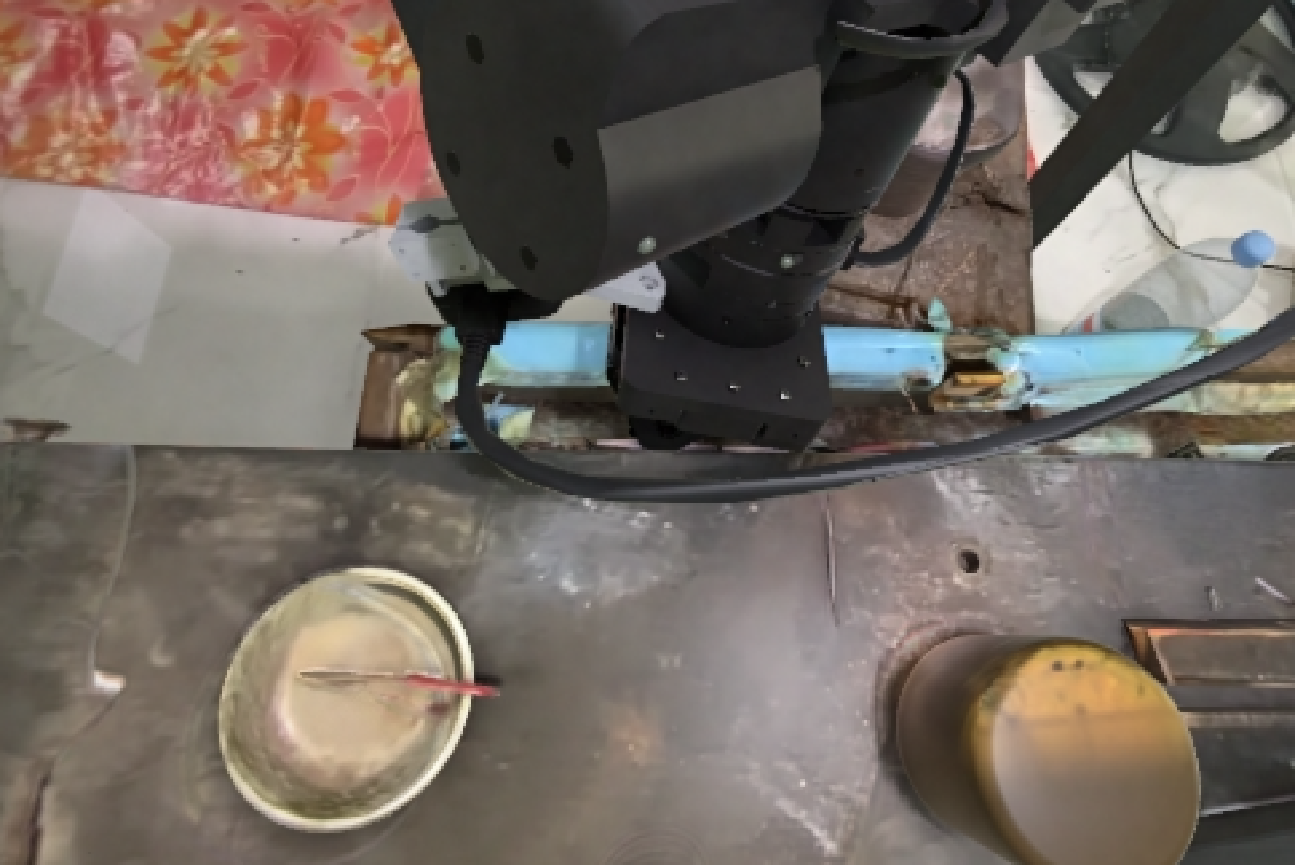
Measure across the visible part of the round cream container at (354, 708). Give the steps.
Actual size ≈ 6.8 cm
Opposite edges: (262, 616), (427, 781)
Apparent size = √((427 − 262)² + (781 − 616)²) = 233 px
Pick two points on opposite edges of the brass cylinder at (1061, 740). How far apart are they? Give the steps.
Actual size ≈ 5.6 cm
Opposite edges: (995, 851), (1115, 650)
Apparent size = √((1115 − 995)² + (851 − 650)²) = 234 px
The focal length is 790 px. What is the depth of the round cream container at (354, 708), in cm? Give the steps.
Distance from the camera = focal length × actual size ÷ apparent size = 790 × 6.8 ÷ 233 = 23.1 cm
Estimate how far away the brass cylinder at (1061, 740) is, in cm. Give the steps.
Distance from the camera = focal length × actual size ÷ apparent size = 790 × 5.6 ÷ 234 = 18.9 cm
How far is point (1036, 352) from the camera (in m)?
0.336
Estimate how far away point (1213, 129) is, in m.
1.192
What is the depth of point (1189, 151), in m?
1.184
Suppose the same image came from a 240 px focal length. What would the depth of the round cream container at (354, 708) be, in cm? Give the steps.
Distance from the camera = focal length × actual size ÷ apparent size = 240 × 6.8 ÷ 233 = 7.0 cm
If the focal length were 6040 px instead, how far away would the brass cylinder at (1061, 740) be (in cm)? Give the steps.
Distance from the camera = focal length × actual size ÷ apparent size = 6040 × 5.6 ÷ 234 = 144.5 cm
